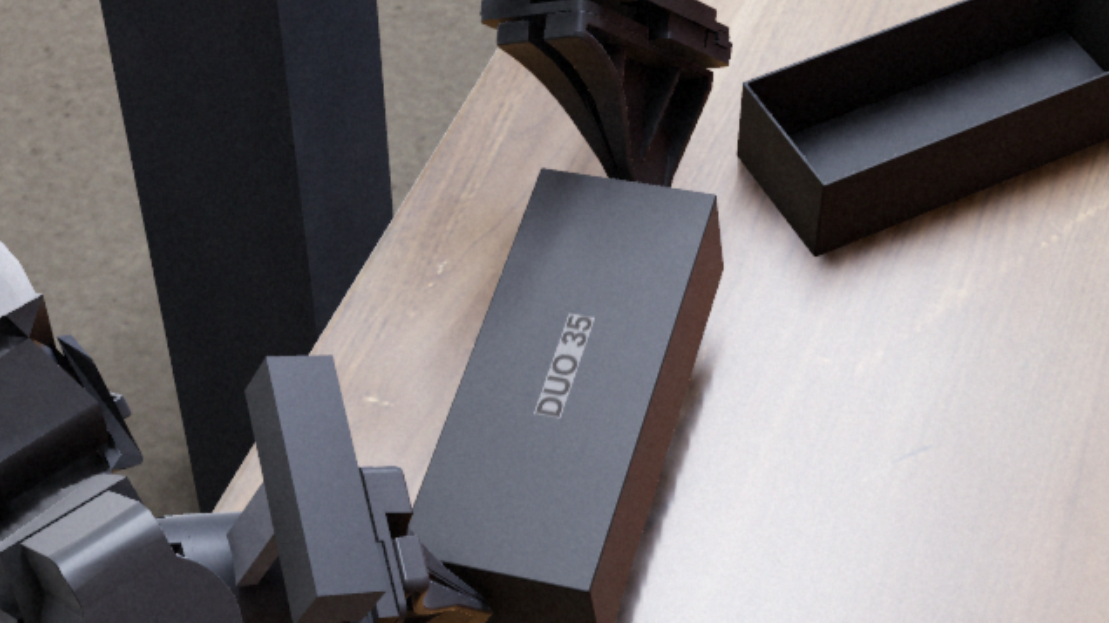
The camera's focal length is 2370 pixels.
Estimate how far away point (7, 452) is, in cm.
81.5
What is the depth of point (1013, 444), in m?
1.079
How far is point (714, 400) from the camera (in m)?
1.097
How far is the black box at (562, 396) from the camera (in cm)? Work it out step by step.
True size ≈ 9.6 cm
Endpoints: (465, 366), (672, 431)
Size in pixels = √((672 - 465)² + (431 - 366)²) = 217 px
Depth = focal length · true size / size in pixels = 2370 · 9.6 / 217 = 104.8 cm
